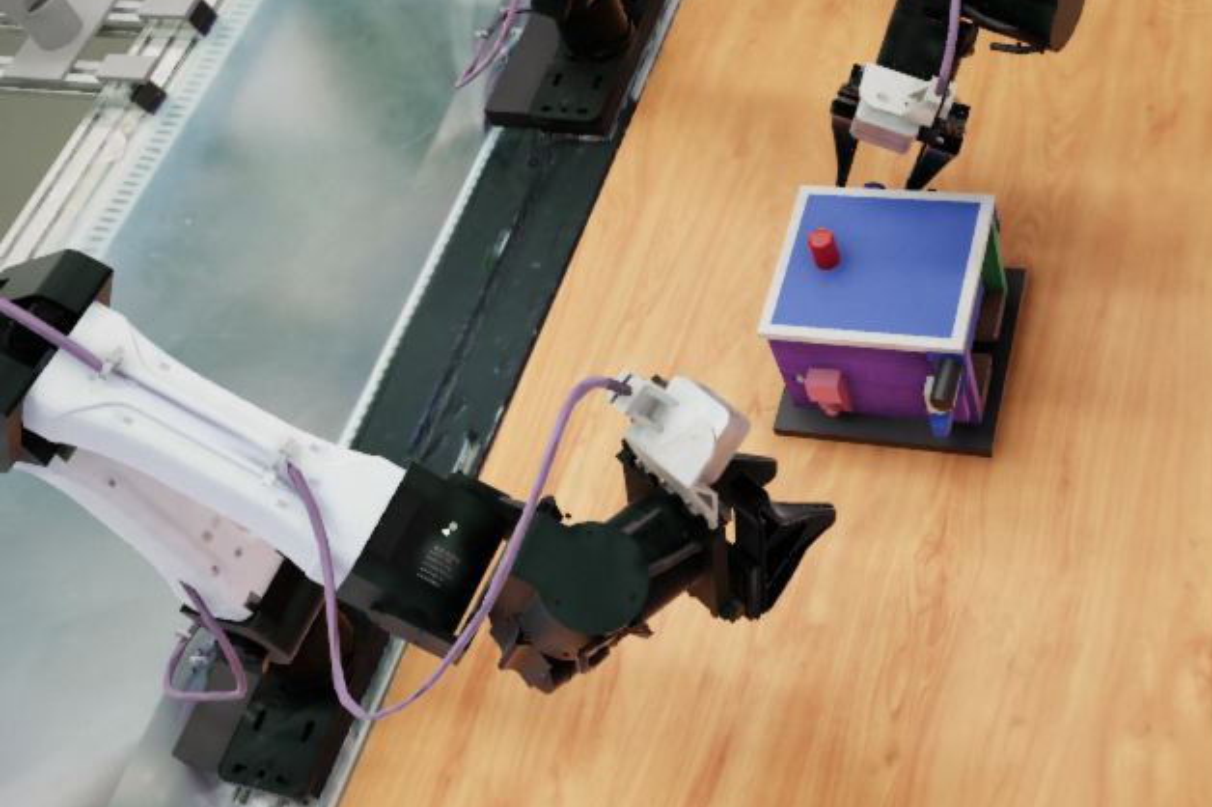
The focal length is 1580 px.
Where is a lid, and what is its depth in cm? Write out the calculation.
Location: (911, 253)
Edge pixels: (783, 242), (976, 292)
Span in pixels = √((976 - 783)² + (292 - 242)²) = 199 px
True span ≈ 14.8 cm
Depth = focal length · true span / span in pixels = 1580 · 14.8 / 199 = 117.5 cm
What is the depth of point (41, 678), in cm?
121.0
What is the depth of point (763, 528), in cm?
84.7
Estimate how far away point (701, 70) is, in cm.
143.4
